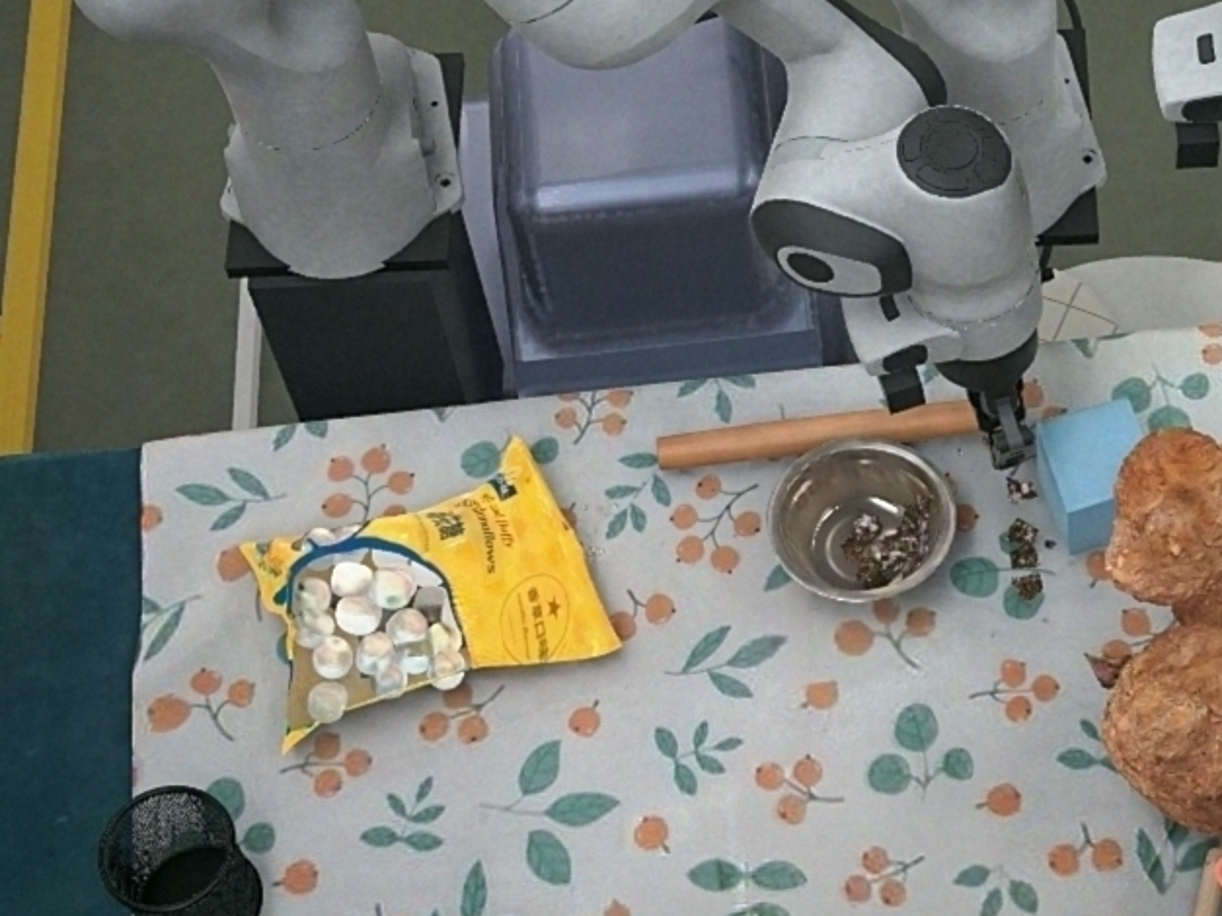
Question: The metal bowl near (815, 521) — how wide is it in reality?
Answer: roughly 0.14 m

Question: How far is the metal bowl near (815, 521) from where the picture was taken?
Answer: roughly 2.21 m

